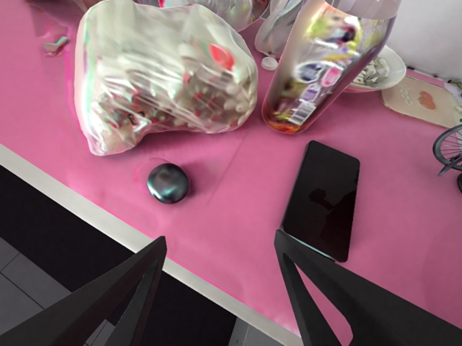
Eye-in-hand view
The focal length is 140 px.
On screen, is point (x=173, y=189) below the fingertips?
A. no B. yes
A
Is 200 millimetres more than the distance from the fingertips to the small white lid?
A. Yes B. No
B
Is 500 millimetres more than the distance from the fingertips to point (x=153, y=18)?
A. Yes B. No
A
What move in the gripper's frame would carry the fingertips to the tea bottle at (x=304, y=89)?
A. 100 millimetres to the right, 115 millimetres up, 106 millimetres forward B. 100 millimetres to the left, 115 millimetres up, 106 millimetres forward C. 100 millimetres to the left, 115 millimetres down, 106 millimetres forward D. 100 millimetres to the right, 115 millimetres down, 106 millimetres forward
A
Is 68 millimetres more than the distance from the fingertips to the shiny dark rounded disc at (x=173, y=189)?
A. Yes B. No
B
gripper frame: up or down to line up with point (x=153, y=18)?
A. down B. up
B
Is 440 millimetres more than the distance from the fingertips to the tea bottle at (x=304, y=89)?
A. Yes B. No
A
